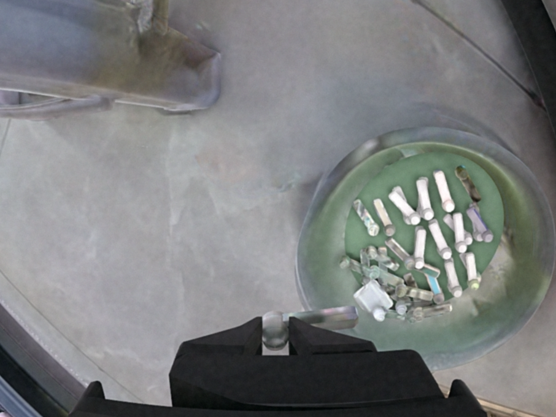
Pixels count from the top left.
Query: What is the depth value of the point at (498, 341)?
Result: 0.384 m
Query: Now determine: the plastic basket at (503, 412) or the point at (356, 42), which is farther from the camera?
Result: The plastic basket at (503, 412)
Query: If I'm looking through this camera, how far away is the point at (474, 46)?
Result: 0.386 m
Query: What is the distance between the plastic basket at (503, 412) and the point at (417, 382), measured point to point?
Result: 0.604 m
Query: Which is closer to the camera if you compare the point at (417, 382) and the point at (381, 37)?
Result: The point at (417, 382)
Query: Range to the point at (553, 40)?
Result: 0.277 m
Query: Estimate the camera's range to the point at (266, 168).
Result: 0.484 m
